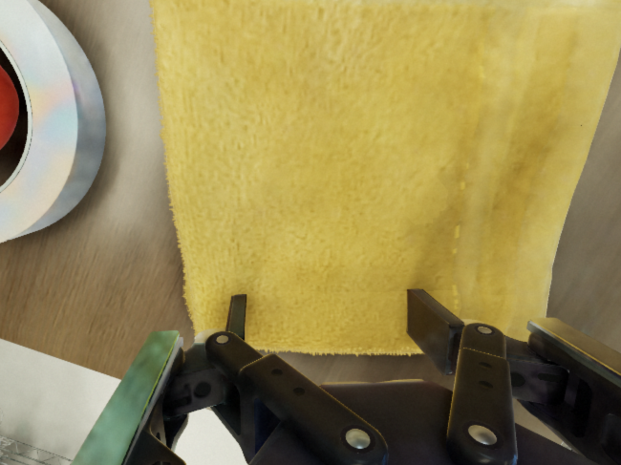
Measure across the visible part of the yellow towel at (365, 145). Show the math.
Physical size ~ 16.4 cm
Edges: (162, 145), (591, 145)
Size in the image = 591 - 162 = 429 px
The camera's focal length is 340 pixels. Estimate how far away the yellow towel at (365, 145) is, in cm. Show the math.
Depth = focal length * physical size / size in the image = 340 * 16.4 / 429 = 13.0 cm
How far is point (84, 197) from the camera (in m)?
0.161
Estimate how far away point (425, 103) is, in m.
0.133
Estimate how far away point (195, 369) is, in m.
0.108
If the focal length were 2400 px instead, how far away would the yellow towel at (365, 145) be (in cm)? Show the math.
Depth = focal length * physical size / size in the image = 2400 * 16.4 / 429 = 91.7 cm
